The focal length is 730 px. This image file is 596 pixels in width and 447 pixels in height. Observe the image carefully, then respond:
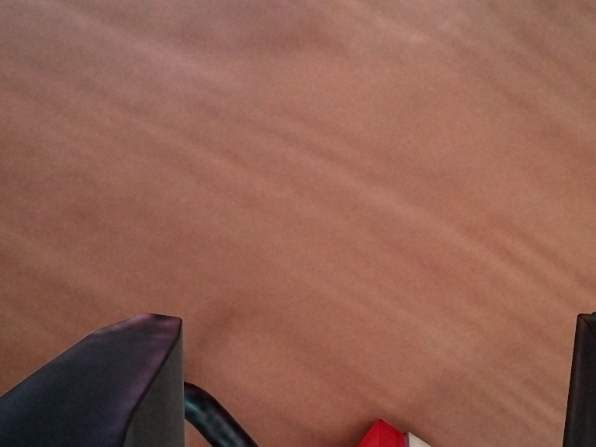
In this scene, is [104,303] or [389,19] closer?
[389,19]

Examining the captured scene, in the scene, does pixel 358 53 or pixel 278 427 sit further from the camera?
pixel 278 427

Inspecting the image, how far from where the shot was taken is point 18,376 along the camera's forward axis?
8.48 inches

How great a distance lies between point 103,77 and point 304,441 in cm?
11.7

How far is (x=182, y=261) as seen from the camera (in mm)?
204

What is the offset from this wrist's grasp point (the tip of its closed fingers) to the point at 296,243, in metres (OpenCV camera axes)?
(-0.011, -0.018, 0.102)

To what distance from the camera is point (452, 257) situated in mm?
195

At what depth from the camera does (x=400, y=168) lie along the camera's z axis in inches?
7.58

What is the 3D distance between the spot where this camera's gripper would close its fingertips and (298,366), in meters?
0.111

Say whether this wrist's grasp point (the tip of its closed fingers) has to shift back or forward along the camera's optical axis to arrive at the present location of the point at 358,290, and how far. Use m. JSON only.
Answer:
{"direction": "forward", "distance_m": 0.103}

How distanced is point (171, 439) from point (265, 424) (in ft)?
0.419

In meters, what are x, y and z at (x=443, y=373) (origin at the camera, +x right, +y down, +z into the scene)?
(0.041, 0.042, 0.202)

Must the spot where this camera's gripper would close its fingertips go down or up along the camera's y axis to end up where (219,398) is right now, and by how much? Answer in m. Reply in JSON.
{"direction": "down", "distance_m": 0.027}

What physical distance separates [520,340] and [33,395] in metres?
0.153

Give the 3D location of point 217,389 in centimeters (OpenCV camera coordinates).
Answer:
(-2.3, 4.8, 21.0)

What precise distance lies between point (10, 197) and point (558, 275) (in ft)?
0.500

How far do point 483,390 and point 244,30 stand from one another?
0.118 metres

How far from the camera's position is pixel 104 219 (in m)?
0.204

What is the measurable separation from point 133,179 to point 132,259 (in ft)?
0.074

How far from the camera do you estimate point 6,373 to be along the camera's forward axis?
216 mm

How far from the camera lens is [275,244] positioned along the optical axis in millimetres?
200

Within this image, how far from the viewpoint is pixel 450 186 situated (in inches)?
7.56

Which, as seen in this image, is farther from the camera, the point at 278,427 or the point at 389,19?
the point at 278,427

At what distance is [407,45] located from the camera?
0.612ft

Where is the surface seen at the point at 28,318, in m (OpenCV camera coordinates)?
(-0.077, 0.027, 0.212)
